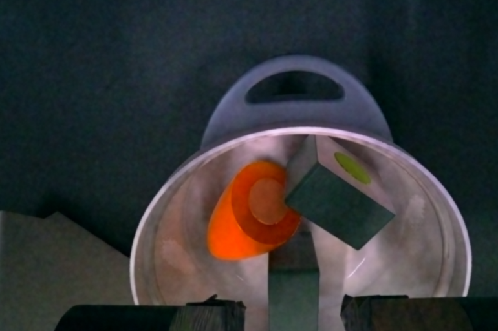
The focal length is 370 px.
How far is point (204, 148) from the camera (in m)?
0.115
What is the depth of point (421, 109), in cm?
16.1
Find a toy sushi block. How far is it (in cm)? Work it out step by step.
Location: (293, 271)
Edges: (267, 287), (319, 287)
Span in the image = 319 − 267 = 52 px
Actual span ≈ 2.1 cm
Depth = focal length × actual span ÷ span in the image = 370 × 2.1 ÷ 52 = 14.9 cm
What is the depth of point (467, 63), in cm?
15.4
